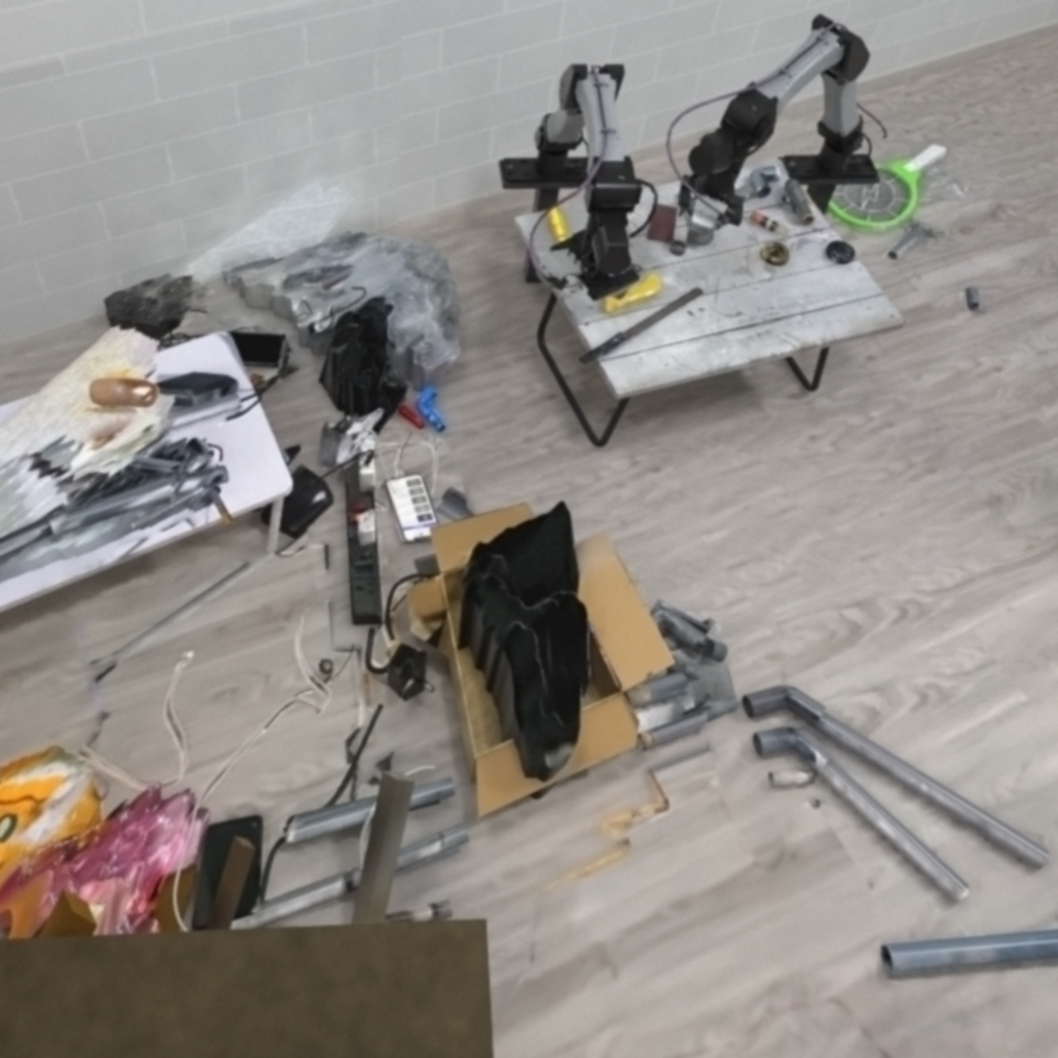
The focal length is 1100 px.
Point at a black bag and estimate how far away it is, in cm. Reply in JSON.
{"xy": [514, 575], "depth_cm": 190.5}
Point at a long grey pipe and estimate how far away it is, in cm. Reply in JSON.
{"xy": [949, 952], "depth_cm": 168.3}
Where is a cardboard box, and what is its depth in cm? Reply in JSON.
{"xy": [468, 696], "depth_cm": 191.9}
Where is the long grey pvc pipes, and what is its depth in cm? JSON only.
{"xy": [869, 809], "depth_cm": 182.0}
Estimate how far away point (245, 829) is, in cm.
174.3
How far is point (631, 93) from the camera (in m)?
2.723
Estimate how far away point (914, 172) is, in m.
2.889
